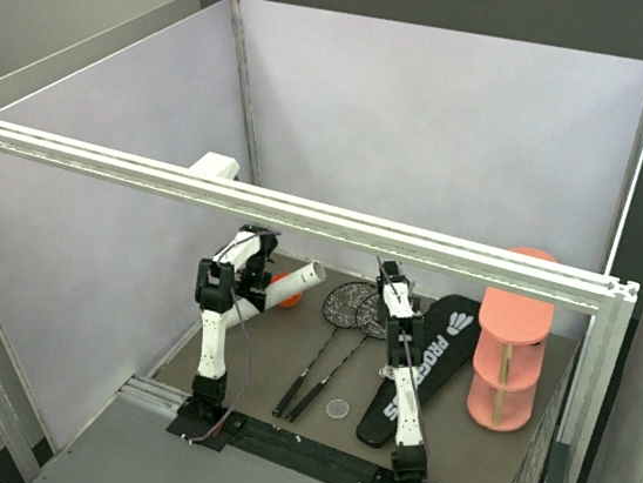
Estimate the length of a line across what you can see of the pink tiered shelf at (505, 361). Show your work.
Physical size ≈ 18.2 cm
Edge pixels: (475, 354), (540, 369)
Apparent size = √((540 - 475)² + (369 - 354)²) = 67 px
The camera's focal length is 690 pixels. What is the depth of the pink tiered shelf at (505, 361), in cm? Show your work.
Distance = focal length · physical size / apparent size = 690 · 18.2 / 67 = 187.4 cm
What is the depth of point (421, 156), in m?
2.120
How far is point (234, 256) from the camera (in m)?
1.854
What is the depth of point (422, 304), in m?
2.377
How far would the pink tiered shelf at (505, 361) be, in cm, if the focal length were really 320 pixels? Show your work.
Distance = focal length · physical size / apparent size = 320 · 18.2 / 67 = 86.9 cm
